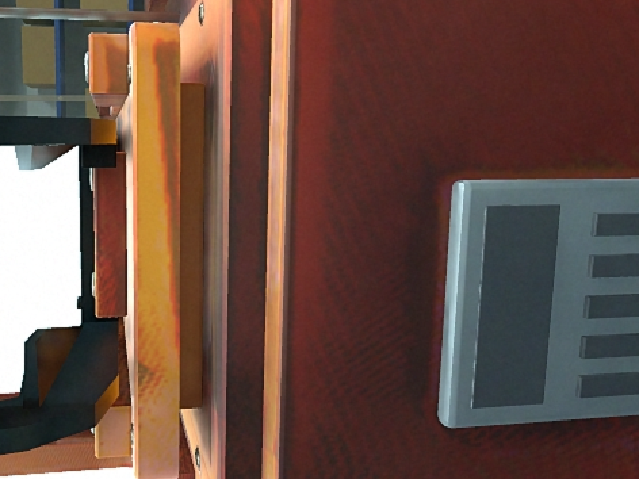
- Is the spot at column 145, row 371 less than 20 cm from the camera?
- yes
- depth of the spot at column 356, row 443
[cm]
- approximately 12.5 cm
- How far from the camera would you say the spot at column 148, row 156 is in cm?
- approximately 11.2 cm
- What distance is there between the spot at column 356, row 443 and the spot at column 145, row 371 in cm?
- approximately 5.0 cm
